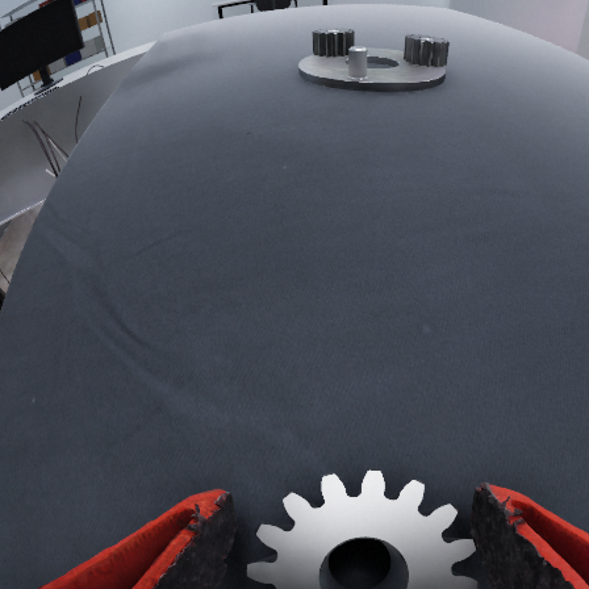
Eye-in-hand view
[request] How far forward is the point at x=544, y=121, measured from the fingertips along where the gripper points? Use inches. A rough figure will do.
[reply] roughly 6 in
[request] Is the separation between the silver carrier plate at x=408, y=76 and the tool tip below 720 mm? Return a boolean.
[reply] true
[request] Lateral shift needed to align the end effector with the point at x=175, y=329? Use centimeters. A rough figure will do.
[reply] left by 6 cm
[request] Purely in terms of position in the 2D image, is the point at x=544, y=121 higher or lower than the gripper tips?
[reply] higher
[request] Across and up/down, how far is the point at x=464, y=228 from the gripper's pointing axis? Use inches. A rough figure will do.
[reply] right by 2 in / up by 3 in
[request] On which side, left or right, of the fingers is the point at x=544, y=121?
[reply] right
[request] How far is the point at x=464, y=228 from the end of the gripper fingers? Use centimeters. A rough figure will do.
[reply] roughly 12 cm
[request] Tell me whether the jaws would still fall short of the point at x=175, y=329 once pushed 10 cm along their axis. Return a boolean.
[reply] false
